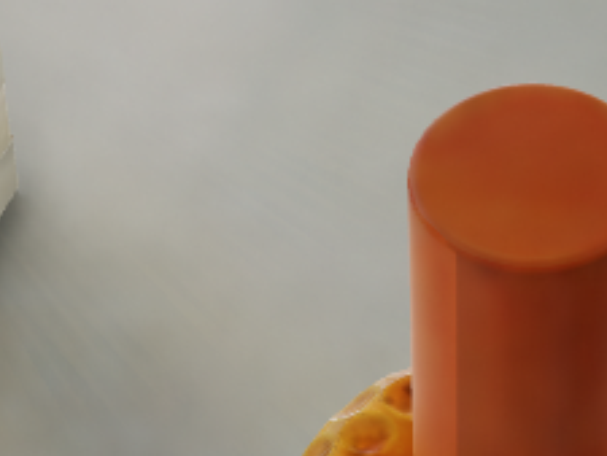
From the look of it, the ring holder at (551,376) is 26.8 inches from the camera.
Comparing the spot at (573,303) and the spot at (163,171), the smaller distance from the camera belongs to the spot at (573,303).
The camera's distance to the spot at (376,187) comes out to 36.5 inches.
